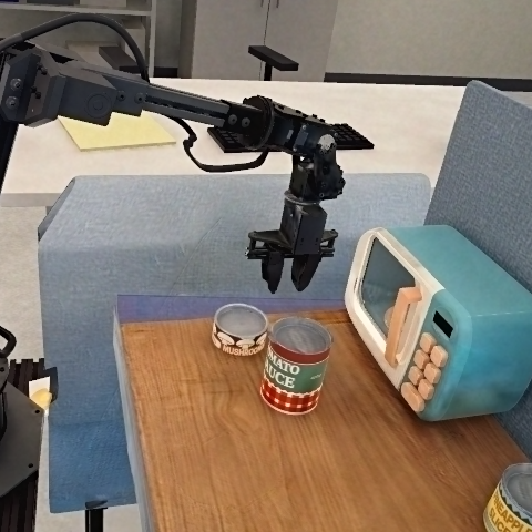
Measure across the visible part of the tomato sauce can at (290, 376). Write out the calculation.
Real size ≈ 6.2 cm
Edge pixels: (264, 372), (322, 383)
Size in the image = sqrt((322 - 264)^2 + (383 - 372)^2) = 59 px
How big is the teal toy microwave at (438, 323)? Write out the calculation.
Real size ≈ 24.4 cm
Edge pixels: (355, 252), (522, 395)
Size in the image = sqrt((522 - 355)^2 + (395 - 252)^2) = 220 px
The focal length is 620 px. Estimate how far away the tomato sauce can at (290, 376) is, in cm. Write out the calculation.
Distance = focal length * real size / size in the image = 620 * 6.2 / 59 = 65.2 cm
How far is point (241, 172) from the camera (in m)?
1.233
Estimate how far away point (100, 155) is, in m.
1.243
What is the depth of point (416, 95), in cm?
184.6
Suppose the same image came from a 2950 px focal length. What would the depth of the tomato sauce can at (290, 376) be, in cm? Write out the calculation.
Distance = focal length * real size / size in the image = 2950 * 6.2 / 59 = 310.0 cm
